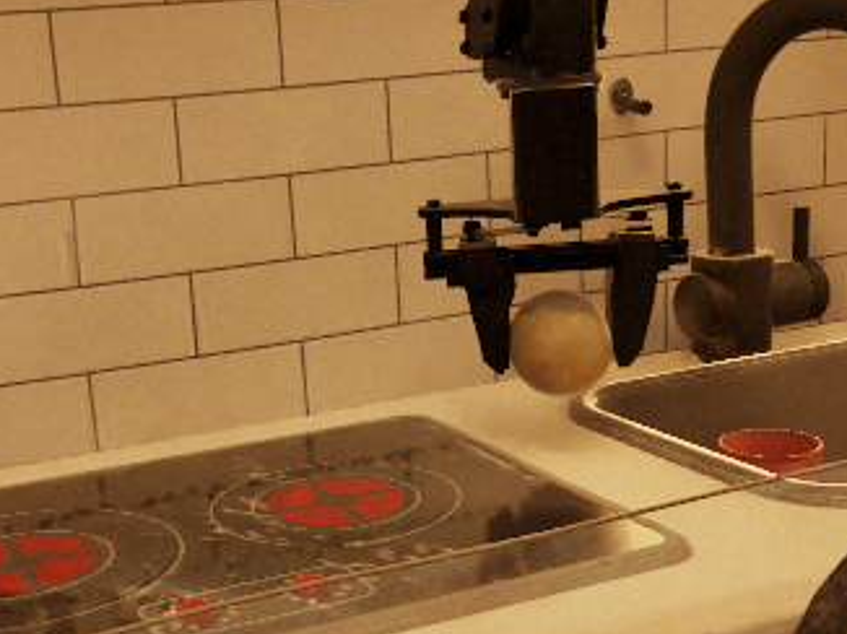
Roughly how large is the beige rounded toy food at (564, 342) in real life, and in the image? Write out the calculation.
True size ~ 3.8 cm
Edge pixels: (509, 342), (612, 342)
Size in the image = 612 - 509 = 103 px
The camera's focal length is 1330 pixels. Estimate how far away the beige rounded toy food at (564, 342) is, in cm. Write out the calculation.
Depth = focal length * true size / size in the image = 1330 * 3.8 / 103 = 49.1 cm
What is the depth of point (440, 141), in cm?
60.5
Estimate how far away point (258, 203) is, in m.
0.580
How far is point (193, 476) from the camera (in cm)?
51.9
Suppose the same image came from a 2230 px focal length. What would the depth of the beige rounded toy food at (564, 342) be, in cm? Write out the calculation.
Depth = focal length * true size / size in the image = 2230 * 3.8 / 103 = 82.3 cm
